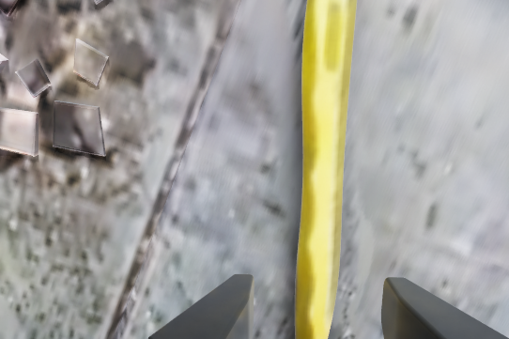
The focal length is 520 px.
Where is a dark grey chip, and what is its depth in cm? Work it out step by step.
Pixel: (87, 137)
Edges: (53, 124), (102, 131)
Apparent size = √((102 − 53)² + (131 − 124)²) = 49 px
Physical size ≈ 1.3 cm
Depth = focal length × physical size ÷ apparent size = 520 × 1.3 ÷ 49 = 13.8 cm
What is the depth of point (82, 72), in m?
0.14
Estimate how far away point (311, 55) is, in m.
0.13
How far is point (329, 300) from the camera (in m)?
0.15
